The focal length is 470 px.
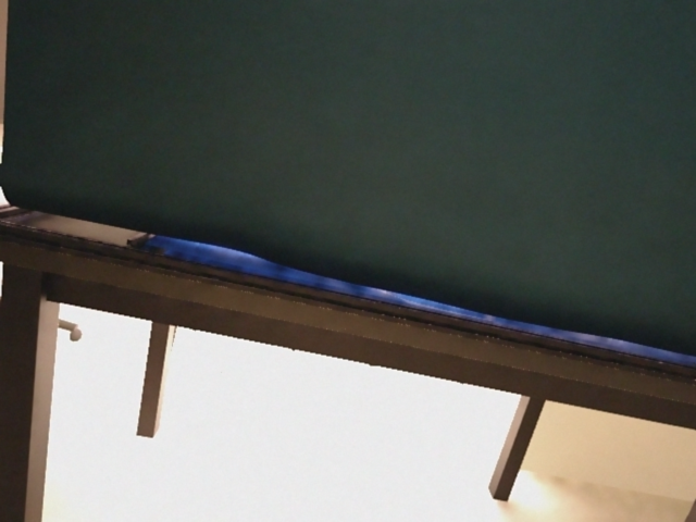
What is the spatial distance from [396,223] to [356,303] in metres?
0.113

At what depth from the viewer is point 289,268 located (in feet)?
2.087

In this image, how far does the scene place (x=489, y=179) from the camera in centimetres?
56.5

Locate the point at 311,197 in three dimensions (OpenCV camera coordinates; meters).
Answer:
(-0.045, -0.079, 0.577)

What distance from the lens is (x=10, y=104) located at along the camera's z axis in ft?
1.767

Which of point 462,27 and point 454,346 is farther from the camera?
point 454,346

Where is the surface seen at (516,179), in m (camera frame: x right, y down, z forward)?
(0.204, -0.098, 0.564)

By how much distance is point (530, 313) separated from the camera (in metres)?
0.634

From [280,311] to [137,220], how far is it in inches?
8.60

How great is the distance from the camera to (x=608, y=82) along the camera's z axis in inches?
20.92

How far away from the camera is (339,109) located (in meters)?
0.541

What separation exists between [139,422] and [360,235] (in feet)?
3.517

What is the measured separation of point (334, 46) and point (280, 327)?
1.175 feet

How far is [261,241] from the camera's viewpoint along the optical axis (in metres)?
0.608

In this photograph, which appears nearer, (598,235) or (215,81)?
(215,81)

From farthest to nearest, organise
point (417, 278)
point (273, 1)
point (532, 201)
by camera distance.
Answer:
1. point (417, 278)
2. point (532, 201)
3. point (273, 1)

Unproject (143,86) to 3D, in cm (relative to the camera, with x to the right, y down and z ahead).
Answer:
(-23.6, -20.1, 53.5)

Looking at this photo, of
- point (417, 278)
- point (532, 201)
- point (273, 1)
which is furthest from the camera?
point (417, 278)

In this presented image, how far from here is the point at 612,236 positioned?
23.15 inches

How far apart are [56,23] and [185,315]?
0.369 metres

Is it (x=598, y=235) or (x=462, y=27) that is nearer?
(x=462, y=27)

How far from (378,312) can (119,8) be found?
17.89 inches

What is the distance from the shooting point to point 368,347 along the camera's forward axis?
643mm
